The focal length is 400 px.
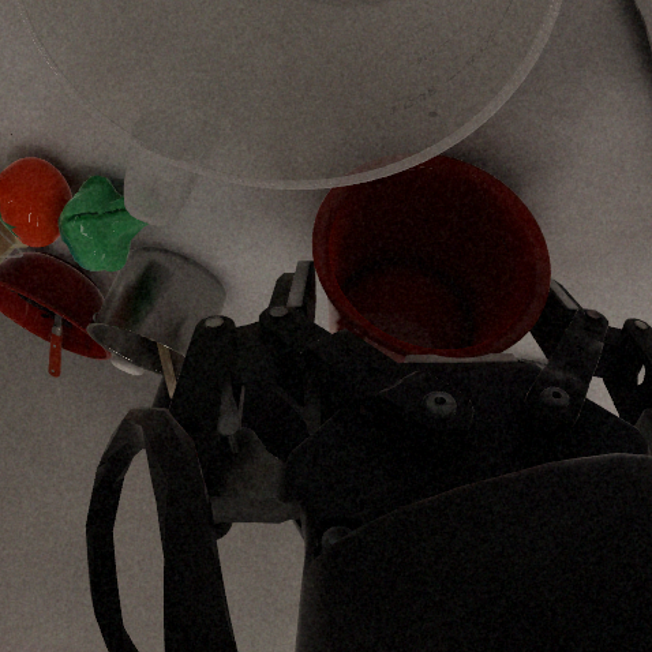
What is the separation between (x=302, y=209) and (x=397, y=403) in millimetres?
151

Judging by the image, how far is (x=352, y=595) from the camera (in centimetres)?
4.1

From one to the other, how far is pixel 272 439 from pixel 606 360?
0.341 metres

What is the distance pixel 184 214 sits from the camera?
0.741 ft

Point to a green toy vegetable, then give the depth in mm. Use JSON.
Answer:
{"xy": [92, 246], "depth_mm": 192}

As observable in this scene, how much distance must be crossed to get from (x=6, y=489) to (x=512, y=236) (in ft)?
2.384

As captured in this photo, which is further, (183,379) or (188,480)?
(183,379)

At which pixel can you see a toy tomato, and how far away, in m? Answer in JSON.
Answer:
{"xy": [34, 188], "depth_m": 0.176}

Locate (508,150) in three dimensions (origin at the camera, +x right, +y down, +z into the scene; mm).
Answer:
(75, -71, 142)

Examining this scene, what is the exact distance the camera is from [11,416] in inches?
19.31

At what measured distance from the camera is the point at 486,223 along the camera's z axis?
16.3cm

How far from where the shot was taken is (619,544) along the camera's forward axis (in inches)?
1.13

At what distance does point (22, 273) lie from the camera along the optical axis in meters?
0.271

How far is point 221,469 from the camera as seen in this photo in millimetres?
78

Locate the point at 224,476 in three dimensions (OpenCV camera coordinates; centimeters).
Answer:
(-2.1, 3.1, 7.6)

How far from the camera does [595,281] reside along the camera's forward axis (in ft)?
0.661

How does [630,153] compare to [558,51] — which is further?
[630,153]

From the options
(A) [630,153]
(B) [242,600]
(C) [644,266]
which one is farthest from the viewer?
(B) [242,600]

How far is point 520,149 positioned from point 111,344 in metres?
0.308
